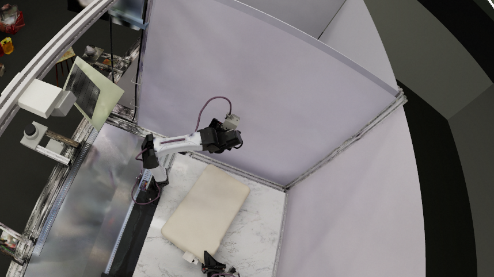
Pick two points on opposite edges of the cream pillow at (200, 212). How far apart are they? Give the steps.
True span ≈ 27.0 cm
Edge pixels: (182, 200), (227, 230)
Apparent span = sqrt((227 - 182)^2 + (230 - 200)^2) = 54 px
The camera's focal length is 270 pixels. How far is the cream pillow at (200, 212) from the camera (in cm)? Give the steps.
Depth = focal length * true span / apparent span = 270 * 27.0 / 54 = 135.0 cm
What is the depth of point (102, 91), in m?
1.124
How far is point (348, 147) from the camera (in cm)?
116.6
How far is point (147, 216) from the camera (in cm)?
129.0
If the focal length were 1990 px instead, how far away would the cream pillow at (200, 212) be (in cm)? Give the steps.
Depth = focal length * true span / apparent span = 1990 * 27.0 / 54 = 995.0 cm
